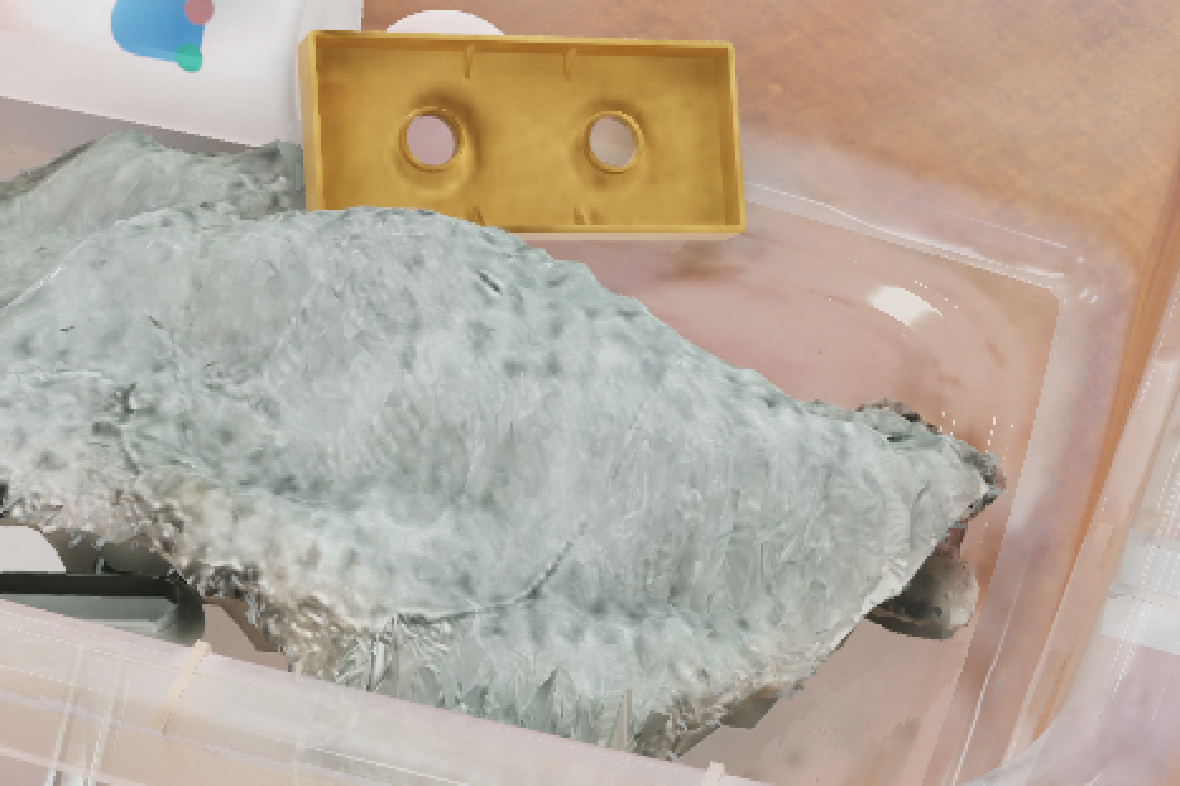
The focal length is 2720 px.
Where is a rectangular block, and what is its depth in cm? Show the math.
Position in the image: (534, 155)
Opposite edges: (301, 130), (740, 143)
Size in pixels = sqrt((740 - 301)^2 + (143 - 130)^2) = 439 px
True size ≈ 9.0 cm
Distance = focal length * true size / size in pixels = 2720 * 9.0 / 439 = 55.8 cm
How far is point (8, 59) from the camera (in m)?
0.542
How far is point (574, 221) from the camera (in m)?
0.538
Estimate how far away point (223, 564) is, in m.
0.446
